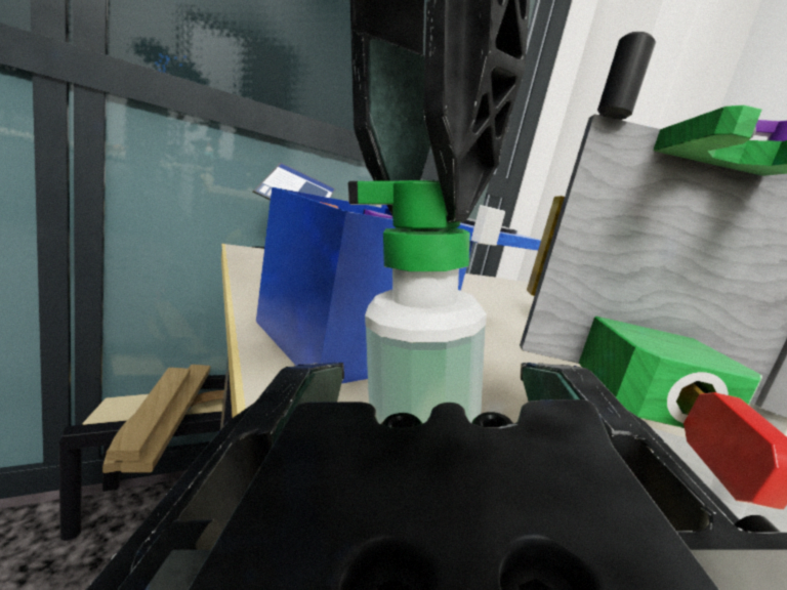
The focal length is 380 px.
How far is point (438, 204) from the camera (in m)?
0.110
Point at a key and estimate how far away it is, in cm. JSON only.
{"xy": [774, 458], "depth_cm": 9.5}
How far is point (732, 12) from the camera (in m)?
1.248
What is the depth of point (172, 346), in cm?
101.9
